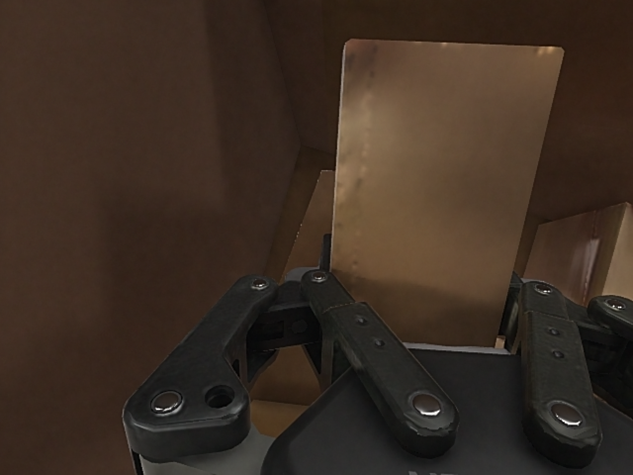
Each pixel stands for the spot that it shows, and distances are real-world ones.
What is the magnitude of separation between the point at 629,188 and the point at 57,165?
554 millimetres

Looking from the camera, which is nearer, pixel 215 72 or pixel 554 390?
pixel 554 390

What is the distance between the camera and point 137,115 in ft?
0.655

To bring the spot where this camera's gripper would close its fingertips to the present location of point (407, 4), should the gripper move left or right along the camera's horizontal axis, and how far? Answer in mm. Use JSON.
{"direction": "right", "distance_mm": 29}

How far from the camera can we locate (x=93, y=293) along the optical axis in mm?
203

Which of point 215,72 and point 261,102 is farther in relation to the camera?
point 261,102

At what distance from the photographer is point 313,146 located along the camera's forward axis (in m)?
0.671

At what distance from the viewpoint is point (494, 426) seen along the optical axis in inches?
2.89

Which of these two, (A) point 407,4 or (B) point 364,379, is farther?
(A) point 407,4

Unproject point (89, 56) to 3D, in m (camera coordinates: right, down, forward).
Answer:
(-0.095, -0.075, 0.158)

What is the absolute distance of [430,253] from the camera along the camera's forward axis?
0.122 metres

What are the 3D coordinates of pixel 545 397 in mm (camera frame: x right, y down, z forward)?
(43, 30, 72)

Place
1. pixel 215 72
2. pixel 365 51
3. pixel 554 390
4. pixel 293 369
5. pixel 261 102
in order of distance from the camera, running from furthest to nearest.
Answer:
pixel 293 369 → pixel 261 102 → pixel 215 72 → pixel 365 51 → pixel 554 390

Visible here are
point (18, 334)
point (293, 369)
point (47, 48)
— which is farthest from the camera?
point (293, 369)

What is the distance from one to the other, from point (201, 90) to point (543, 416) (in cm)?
26.3

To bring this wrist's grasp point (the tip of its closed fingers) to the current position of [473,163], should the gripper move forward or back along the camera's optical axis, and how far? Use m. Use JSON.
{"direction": "back", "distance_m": 0.056}

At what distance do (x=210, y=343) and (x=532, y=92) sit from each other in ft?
0.355

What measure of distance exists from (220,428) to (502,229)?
9.8 cm

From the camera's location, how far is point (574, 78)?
11.73 inches

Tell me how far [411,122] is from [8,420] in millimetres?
208

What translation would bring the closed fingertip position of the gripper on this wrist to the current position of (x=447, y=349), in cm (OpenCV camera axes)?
(-0.5, 2.1, -7.3)

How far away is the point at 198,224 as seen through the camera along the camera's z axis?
1.042ft

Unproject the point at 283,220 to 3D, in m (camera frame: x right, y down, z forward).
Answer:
(-0.058, -0.030, 0.665)

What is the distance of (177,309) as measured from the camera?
322mm

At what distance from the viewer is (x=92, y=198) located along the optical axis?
0.598 feet

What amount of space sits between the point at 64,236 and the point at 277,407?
0.518m

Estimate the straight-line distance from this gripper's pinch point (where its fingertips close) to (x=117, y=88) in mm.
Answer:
153
